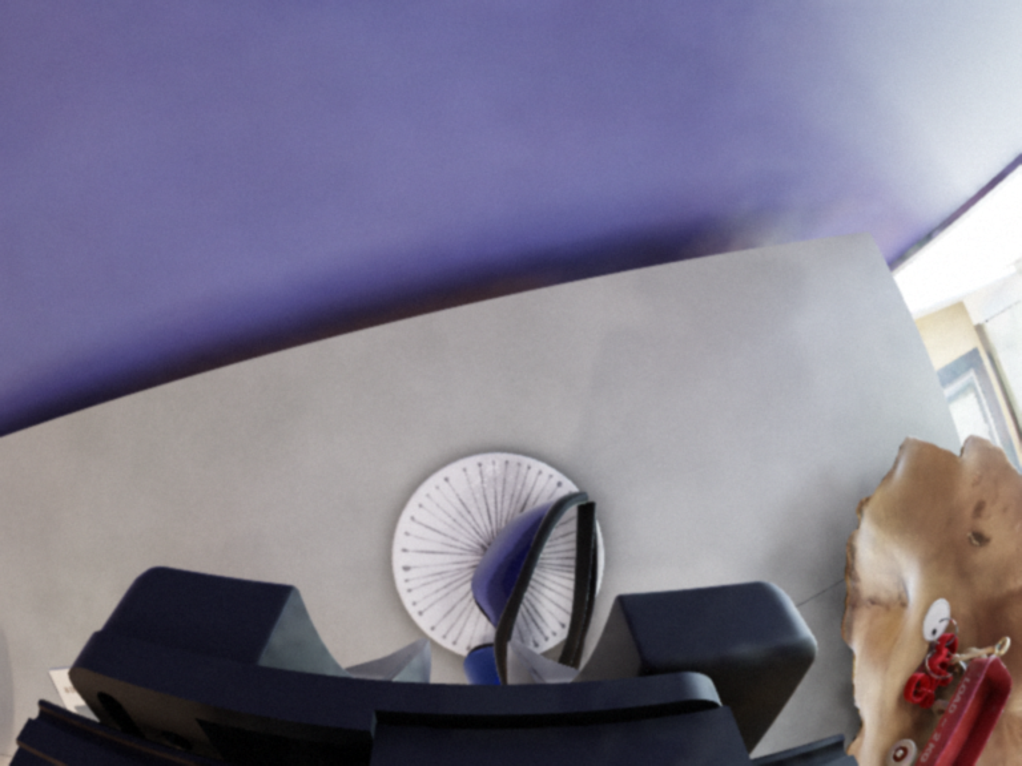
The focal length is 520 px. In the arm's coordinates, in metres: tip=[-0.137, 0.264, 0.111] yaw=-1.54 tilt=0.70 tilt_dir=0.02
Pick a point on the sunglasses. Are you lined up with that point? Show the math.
Sunglasses: pixel (507, 559)
Going straight down, the gripper lands at: (469, 614)
Error right in the image: about 0.017 m
Error up in the image: about 0.028 m
Image right, in the arm's axes = (cos(yaw), sin(yaw)) = (cos(-1.54), sin(-1.54)) = (0.031, -1.000)
Image up, in the arm's axes = (-sin(yaw), cos(yaw)) = (1.000, 0.031)
Move = error right * image right + error up * image up = 0.017 * (0.031, -1.000) + 0.028 * (1.000, 0.031) = (0.029, -0.016) m
New position = tip + move = (-0.137, 0.264) + (0.029, -0.016) = (-0.108, 0.248) m
Distance to move = sqrt(0.029^2 + (-0.016)^2) = 0.033 m
Lined up (within 0.02 m)? 0.033 >= 0.02, so no
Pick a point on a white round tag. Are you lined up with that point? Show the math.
White round tag: pixel (938, 617)
Going straight down, the gripper lands at: (469, 614)
Error right in the image: about 0.300 m
Error up in the image: about -0.040 m
Image right, in the arm's axes = (cos(yaw), sin(yaw)) = (cos(-1.54), sin(-1.54)) = (0.031, -1.000)
Image up, in the arm's axes = (-sin(yaw), cos(yaw)) = (1.000, 0.031)
Move = error right * image right + error up * image up = 0.300 * (0.031, -1.000) + (-0.040) * (1.000, 0.031) = (-0.031, -0.301) m
New position = tip + move = (-0.137, 0.264) + (-0.031, -0.301) = (-0.168, -0.037) m
Distance to move = sqrt((-0.031)^2 + (-0.301)^2) = 0.303 m
Lined up (within 0.02 m)? 0.303 >= 0.02, so no
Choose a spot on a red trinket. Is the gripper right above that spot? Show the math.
Red trinket: pixel (937, 673)
Going straight down, the gripper lands at: (469, 614)
Error right in the image: about 0.304 m
Error up in the image: about -0.080 m
Image right, in the arm's axes = (cos(yaw), sin(yaw)) = (cos(-1.54), sin(-1.54)) = (0.031, -1.000)
Image up, in the arm's axes = (-sin(yaw), cos(yaw)) = (1.000, 0.031)
Move = error right * image right + error up * image up = 0.304 * (0.031, -1.000) + (-0.080) * (1.000, 0.031) = (-0.071, -0.306) m
New position = tip + move = (-0.137, 0.264) + (-0.071, -0.306) = (-0.208, -0.042) m
Distance to move = sqrt((-0.071)^2 + (-0.306)^2) = 0.314 m
Lined up (within 0.02 m)? 0.314 >= 0.02, so no
